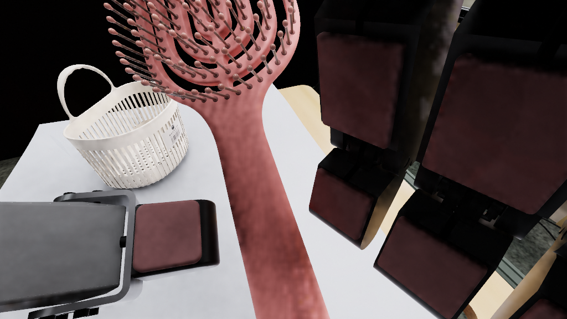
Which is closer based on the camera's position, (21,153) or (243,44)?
(243,44)

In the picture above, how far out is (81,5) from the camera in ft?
3.60

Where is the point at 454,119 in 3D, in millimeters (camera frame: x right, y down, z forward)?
(37, -9, 53)

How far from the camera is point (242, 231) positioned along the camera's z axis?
0.09 meters

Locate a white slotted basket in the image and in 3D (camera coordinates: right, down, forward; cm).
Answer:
(166,137), at (-17.1, -3.2, 36.1)

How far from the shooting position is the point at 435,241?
69mm

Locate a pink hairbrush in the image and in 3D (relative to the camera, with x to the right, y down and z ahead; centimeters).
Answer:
(266, 205), at (-0.6, 1.7, 9.1)

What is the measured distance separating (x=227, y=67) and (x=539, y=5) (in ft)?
0.28

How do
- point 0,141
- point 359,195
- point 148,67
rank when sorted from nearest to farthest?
point 359,195 → point 148,67 → point 0,141

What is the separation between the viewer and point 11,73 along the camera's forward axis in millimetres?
1150

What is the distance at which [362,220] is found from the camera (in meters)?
0.08

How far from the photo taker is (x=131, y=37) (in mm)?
1223

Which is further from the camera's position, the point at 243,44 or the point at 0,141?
the point at 0,141

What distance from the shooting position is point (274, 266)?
91 millimetres

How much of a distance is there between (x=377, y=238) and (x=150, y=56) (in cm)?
30.1

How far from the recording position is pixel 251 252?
93 mm

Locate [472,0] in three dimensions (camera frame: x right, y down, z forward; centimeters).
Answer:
(84.2, -70.9, 109.7)

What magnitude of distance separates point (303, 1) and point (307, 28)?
0.527ft

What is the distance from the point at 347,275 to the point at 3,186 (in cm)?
52.7
